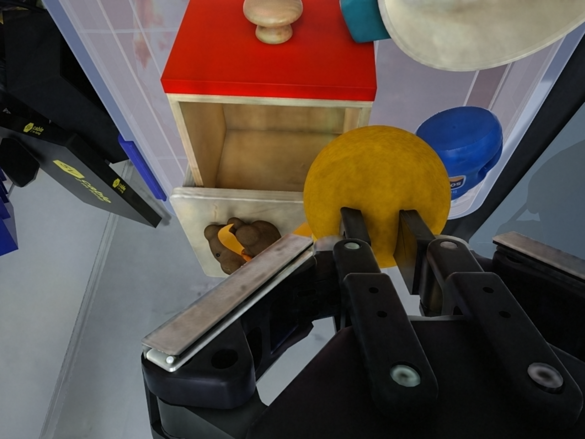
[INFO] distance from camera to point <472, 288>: 3.9 in
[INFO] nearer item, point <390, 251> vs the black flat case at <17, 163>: point <390, 251>
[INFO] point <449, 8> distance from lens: 10.4 in
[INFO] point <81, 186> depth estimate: 25.4 in
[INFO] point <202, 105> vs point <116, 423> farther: point <116, 423>
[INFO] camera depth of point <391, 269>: 49.2 in
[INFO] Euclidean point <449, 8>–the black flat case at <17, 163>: 23.0 in
